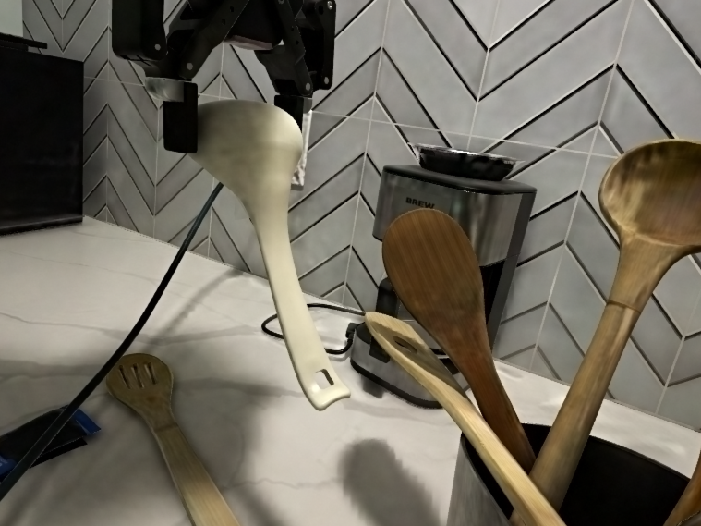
**If I'm looking through this camera, how far away is the tall wooden spoon at x=637, y=200? In centimetres, please.**
29.3cm

**Say the depth of the cream cooking utensil at x=240, y=145. In centimetres, please.**
25.5cm

**depth from camera for point x=571, y=278
In centimetres, please.**
59.7cm

